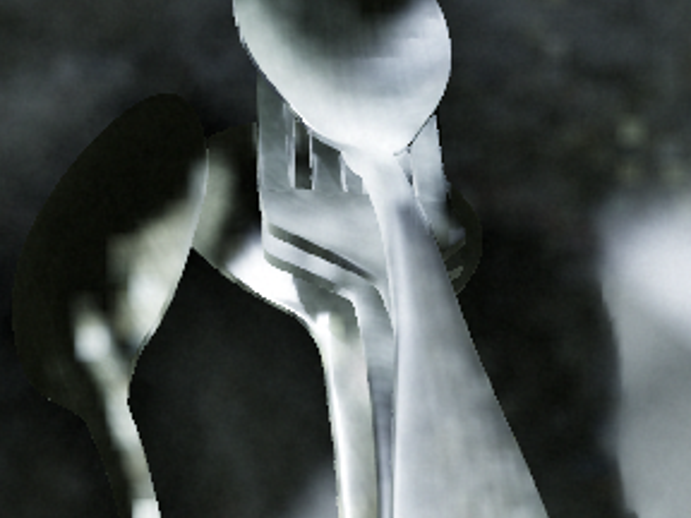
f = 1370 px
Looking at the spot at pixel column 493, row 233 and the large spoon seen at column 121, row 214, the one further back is the spot at pixel column 493, row 233.
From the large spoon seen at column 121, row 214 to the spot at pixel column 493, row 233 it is 6.0 cm.
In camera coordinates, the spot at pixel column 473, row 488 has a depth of 10.7 cm.
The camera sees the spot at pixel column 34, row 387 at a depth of 17.9 cm.
